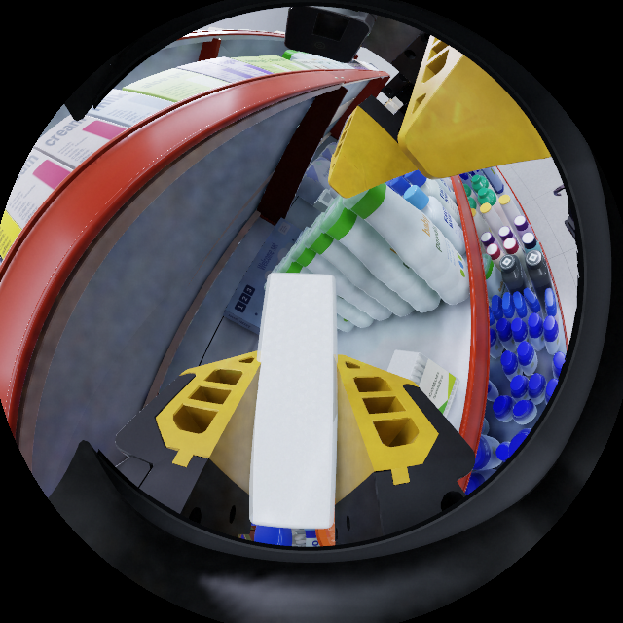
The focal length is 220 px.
Estimate the distance between the camera and the white box located at (x=309, y=367). Roughly is fine. Tell me briefly.
8 centimeters from the camera.
Estimate the distance between the camera and the surface at (x=374, y=399). Roughly is fine. Tell me briefly.
6 centimeters from the camera.
Estimate the distance between the camera and the surface at (x=203, y=297). Roughly is fine. Tell me briefly.
53 centimeters from the camera.
Estimate the distance between the camera and the surface at (x=138, y=247). Roughly is fine. Tell me briefly.
15 centimeters from the camera.
Estimate the distance between the camera and the surface at (x=142, y=146). Roughly is fine. Tell me briefly.
8 centimeters from the camera.
Estimate the distance between the camera and the surface at (x=392, y=284). Roughly is fine. Tell me briefly.
24 centimeters from the camera.
Is the surface at (x=394, y=235) or the surface at (x=218, y=370) the nearer one? Answer in a sentence.
I'd say the surface at (x=218, y=370).
